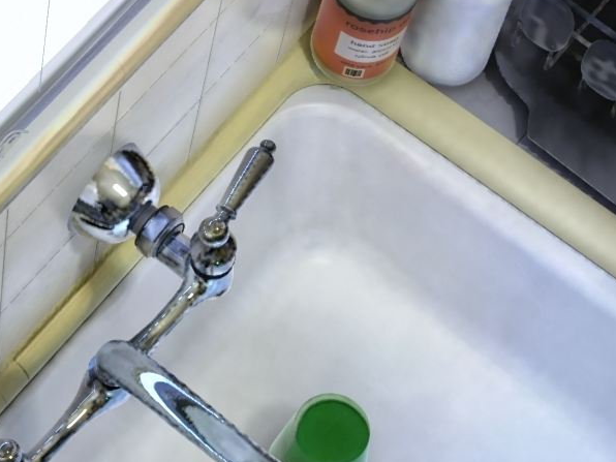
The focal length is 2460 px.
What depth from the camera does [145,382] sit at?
1.537 meters

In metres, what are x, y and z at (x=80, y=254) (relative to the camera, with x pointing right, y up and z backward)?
(-0.159, -0.017, -1.717)

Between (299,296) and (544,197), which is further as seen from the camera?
(299,296)

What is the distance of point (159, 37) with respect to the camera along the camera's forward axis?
1554 millimetres

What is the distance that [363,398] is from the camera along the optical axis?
1.942 m

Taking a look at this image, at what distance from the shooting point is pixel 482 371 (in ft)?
6.451

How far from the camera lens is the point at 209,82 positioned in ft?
5.652

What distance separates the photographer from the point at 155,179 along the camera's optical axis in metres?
1.643

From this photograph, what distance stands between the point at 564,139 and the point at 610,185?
0.050 m

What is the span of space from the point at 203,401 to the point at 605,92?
43.4cm

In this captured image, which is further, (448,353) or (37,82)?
(448,353)

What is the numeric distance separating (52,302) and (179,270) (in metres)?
0.140

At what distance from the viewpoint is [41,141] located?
1499mm

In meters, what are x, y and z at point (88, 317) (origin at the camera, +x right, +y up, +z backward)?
(-0.158, -0.062, -1.768)

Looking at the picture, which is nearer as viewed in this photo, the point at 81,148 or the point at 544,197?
the point at 81,148

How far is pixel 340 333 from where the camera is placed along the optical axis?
1.964m

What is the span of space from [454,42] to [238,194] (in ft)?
0.999
